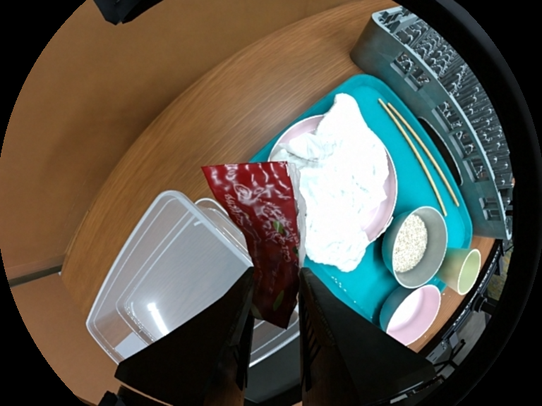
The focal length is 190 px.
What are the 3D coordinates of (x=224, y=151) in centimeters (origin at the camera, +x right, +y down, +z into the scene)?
(-6.7, -7.3, 25.7)

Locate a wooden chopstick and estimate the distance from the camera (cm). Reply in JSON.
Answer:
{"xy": [443, 177], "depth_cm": 24.0}

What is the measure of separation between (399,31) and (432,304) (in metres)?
0.573

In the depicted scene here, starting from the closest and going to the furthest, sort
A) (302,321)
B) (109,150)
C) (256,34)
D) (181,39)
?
(302,321) < (181,39) < (109,150) < (256,34)

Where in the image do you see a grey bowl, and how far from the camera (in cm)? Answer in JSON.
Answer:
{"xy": [434, 251], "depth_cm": 21.9}

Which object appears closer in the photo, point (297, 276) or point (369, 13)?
point (297, 276)

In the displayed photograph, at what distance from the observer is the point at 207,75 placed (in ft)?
0.843

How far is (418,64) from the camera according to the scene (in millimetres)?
157

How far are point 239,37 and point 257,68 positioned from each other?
2.67 inches

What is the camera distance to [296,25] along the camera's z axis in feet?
0.839

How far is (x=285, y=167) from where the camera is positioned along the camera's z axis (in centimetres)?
9.1

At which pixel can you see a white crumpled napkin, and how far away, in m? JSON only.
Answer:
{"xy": [355, 151], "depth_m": 0.213}

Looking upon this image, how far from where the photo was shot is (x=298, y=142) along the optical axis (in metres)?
0.169

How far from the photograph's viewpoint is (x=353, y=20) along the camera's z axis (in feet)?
0.836

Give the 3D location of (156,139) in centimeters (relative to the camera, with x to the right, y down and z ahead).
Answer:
(-18.7, -10.3, 25.8)

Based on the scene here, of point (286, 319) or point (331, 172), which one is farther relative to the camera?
point (331, 172)

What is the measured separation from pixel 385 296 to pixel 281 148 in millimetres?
286

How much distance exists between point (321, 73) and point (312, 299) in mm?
324

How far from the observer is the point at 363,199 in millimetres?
221

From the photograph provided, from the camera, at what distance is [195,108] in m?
0.257
